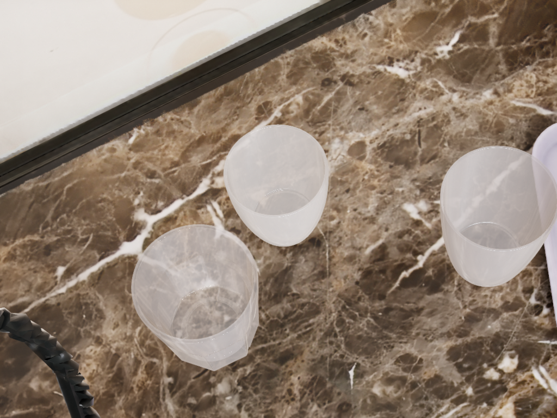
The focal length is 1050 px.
**Question:** Is the camera more than 40 centimeters away from pixel (463, 102)? Reply YES or NO.
**Answer:** YES

**Question:** How much distance lies between the frosted clear glass at (482, 219) and pixel (103, 362), point to point (cm)?
**Answer:** 29.8 centimeters

**Question:** What's the z-distance of the frosted clear glass at (482, 219) from the camera (cm)?
**Answer:** 78.3 centimeters

